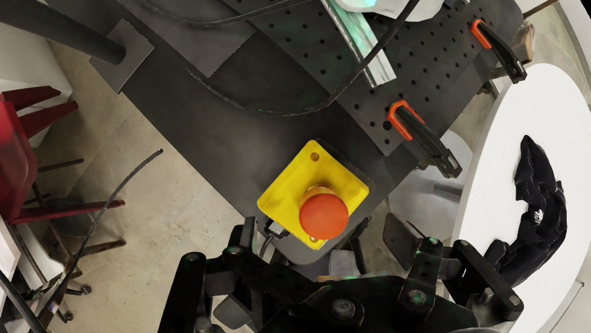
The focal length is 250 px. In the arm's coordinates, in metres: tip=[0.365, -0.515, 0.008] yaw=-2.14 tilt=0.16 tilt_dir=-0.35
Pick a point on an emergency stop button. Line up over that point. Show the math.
Emergency stop button: pixel (314, 219)
Going straight down, the gripper lands at: (318, 217)
Error right in the image ≈ -0.003 m
Error up in the image ≈ -0.002 m
Image right, in the arm's axes = (cos(yaw), sin(yaw)) = (cos(-2.14), sin(-2.14)) = (-0.539, -0.842)
Image up, in the arm's axes = (-sin(yaw), cos(yaw)) = (0.842, -0.539)
Move = error right × image right + error up × image up = -0.003 × (-0.539, -0.842) + (-0.002) × (0.842, -0.539) = (0.000, 0.004) m
New position = tip + move = (0.365, -0.515) + (0.000, 0.004) = (0.365, -0.511) m
Length of the move = √(0.000² + 0.004²) = 0.004 m
Lined up before the move (within 0.02 m)? 0.004 < 0.02, so yes
